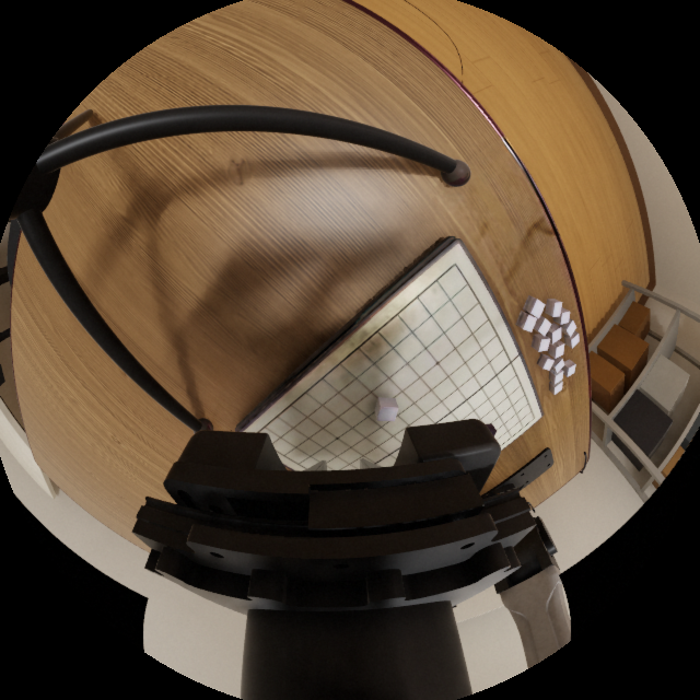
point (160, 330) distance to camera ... 14 centimetres.
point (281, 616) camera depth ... 3 centimetres.
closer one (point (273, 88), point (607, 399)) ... Point (273, 88).
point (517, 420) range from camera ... 18 centimetres.
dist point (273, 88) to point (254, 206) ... 8 centimetres.
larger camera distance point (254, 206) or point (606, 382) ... Point (606, 382).
